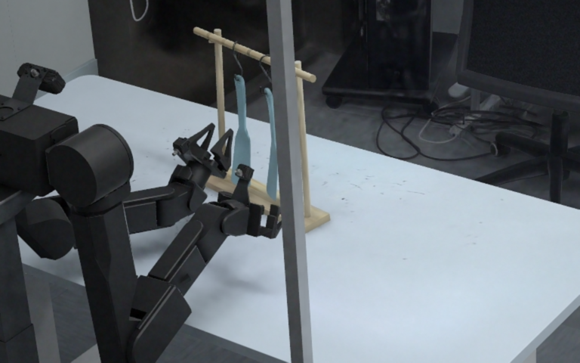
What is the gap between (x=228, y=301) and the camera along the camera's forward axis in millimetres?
3319

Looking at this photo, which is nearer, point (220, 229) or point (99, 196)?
point (99, 196)

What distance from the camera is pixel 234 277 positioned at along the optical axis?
3.399 metres

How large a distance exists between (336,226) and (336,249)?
9.9 cm

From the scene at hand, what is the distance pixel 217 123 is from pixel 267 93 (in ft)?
1.898

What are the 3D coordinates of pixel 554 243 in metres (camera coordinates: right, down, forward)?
(0.557, 0.131, 3.443)

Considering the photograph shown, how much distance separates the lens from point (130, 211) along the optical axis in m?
3.405

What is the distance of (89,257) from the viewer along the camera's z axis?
2.961 metres

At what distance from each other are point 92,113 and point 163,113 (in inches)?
7.22

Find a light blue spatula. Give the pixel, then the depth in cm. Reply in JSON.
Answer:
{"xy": [240, 153], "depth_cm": 362.4}

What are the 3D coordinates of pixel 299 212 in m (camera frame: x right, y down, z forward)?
(0.016, 0.055, 2.854)

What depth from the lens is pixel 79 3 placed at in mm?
5041

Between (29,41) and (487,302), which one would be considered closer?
(487,302)

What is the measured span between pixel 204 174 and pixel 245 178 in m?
0.257

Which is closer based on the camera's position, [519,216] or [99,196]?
[99,196]

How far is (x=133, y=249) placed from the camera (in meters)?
3.521

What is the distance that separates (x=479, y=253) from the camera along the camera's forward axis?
3.425m

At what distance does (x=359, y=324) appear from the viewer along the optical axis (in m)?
3.217
